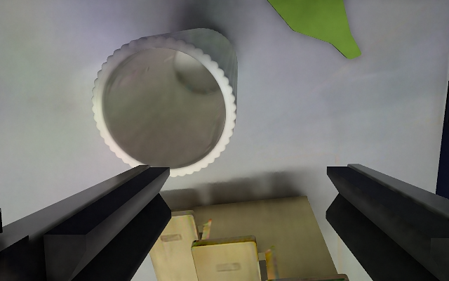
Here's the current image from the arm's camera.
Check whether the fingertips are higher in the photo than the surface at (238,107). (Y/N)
N.
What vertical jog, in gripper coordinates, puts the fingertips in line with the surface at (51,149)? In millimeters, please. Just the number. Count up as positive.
-22
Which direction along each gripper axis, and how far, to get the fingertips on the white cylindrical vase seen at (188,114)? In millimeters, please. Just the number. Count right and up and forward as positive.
(-50, 25, 154)
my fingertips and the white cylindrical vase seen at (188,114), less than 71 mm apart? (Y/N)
N.
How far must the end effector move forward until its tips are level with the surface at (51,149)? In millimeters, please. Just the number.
263
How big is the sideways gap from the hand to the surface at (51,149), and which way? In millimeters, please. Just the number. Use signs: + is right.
-248
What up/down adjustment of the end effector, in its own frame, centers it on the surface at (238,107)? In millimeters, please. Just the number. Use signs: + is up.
32
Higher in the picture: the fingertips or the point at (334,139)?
The point at (334,139).
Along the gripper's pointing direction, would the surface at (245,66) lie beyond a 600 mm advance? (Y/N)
N.
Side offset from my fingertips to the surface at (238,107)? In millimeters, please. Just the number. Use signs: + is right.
-6
